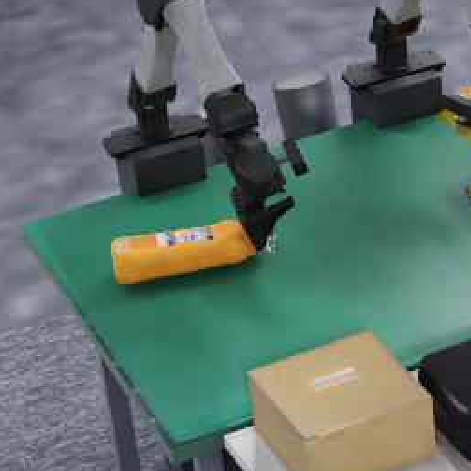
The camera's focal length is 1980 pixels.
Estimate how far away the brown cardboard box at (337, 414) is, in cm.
315.6
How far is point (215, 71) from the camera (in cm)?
339.5
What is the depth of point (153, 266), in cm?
349.5
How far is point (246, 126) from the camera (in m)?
3.429
